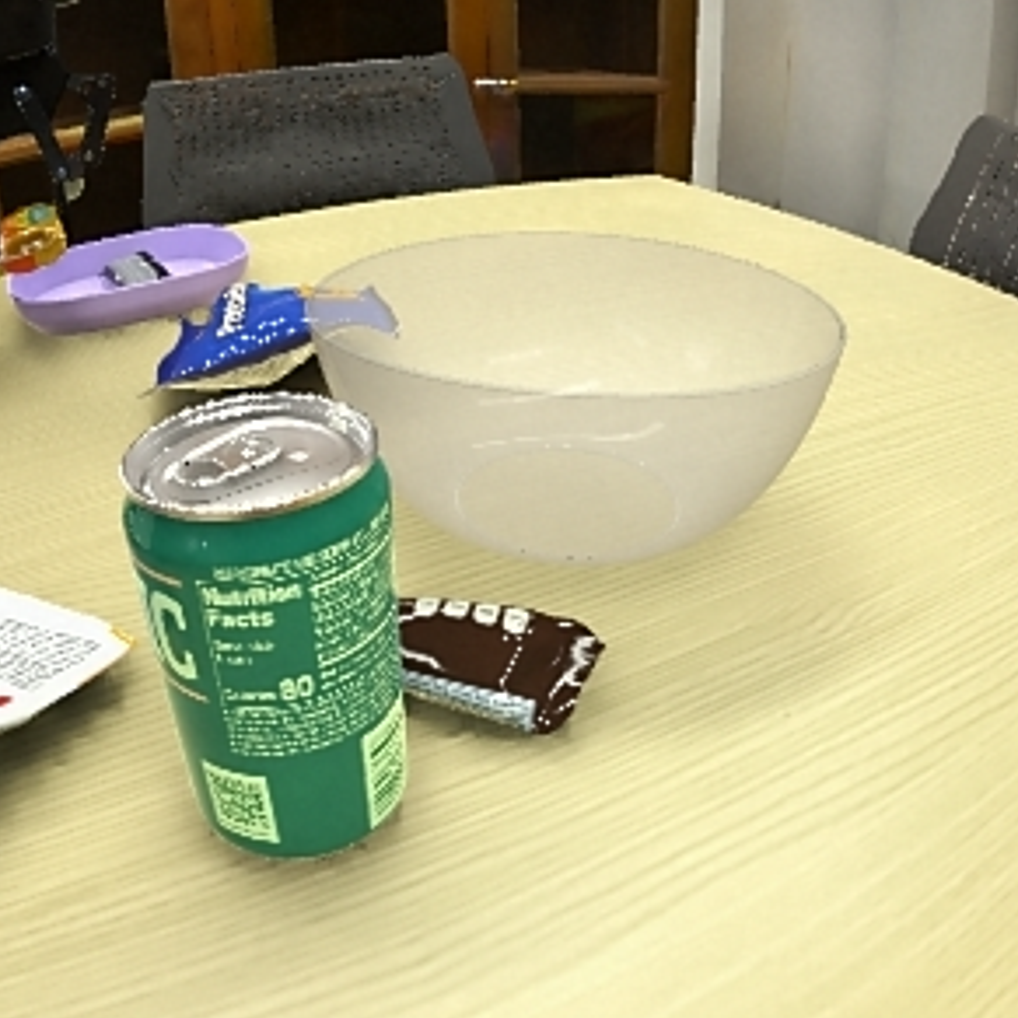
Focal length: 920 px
For my lab report, what is the width of the green soda can?
A) 23.7 centimeters
B) 5.4 centimeters
C) 11.3 centimeters
B)
Quick question, how long is the green soda can?
A) 24.4 centimeters
B) 11.1 centimeters
C) 117.9 centimeters
D) 53.6 centimeters
B)
I'd like to know which is nearer the camera: the green soda can or the blue snack bag near column 278, row 330.
A) the blue snack bag
B) the green soda can
B)
Camera-to-orange snack bar near column 47, row 239 range?
A) 70.3 centimeters
B) 33.1 centimeters
C) 22.7 centimeters
D) 48.3 centimeters
D)
I need to know which is nearer the camera, the translucent white bowl or the brown snack bar near column 463, row 655.
A) the translucent white bowl
B) the brown snack bar
B)
How far apart, point to point, are the green soda can near column 285, row 743 and the orange snack bar near column 47, row 239?
A) 42.0 centimeters
B) 60.4 centimeters
A)
